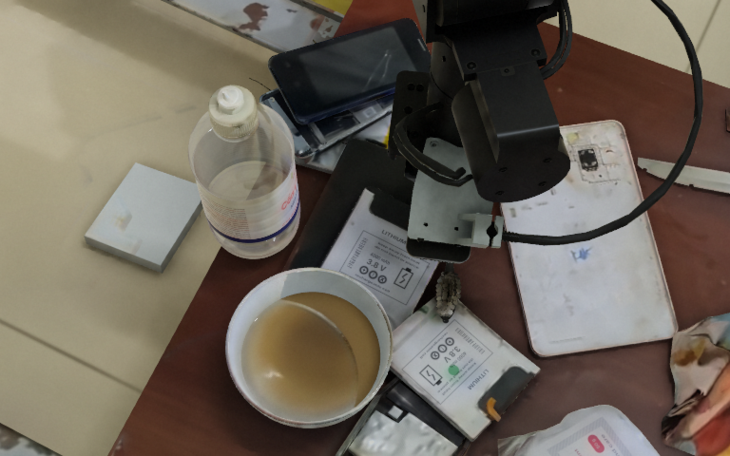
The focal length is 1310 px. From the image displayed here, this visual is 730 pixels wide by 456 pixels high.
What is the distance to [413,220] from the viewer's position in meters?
0.84

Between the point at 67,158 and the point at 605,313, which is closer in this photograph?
the point at 605,313

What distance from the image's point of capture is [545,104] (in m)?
0.73

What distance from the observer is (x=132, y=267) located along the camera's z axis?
1098 millimetres

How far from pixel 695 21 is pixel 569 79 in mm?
261

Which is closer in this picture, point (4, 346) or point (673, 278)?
point (673, 278)

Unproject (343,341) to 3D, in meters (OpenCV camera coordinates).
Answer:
(-0.015, 0.078, 0.896)

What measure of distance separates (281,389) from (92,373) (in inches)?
9.48

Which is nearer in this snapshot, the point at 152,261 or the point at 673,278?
the point at 673,278

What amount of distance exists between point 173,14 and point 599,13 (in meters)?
0.40

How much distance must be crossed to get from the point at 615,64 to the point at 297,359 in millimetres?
354

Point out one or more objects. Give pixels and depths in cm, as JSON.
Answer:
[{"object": "white bowl", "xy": [316, 365], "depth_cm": 88.9}, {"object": "white battery", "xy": [495, 373], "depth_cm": 90.4}, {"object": "flat white box", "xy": [142, 224], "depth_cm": 109.4}, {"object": "clear alcohol bottle", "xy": [250, 174], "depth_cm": 84.1}, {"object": "black phone", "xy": [308, 78], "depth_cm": 99.4}]

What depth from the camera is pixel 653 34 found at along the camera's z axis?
121.6 cm

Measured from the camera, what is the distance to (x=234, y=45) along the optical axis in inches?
46.94

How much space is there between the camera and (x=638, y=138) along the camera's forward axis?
100.0 cm

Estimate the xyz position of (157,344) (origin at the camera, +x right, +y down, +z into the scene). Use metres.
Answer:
(-0.169, 0.095, 1.070)

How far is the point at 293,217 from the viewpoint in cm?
92.2

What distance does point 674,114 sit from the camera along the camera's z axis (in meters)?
1.01
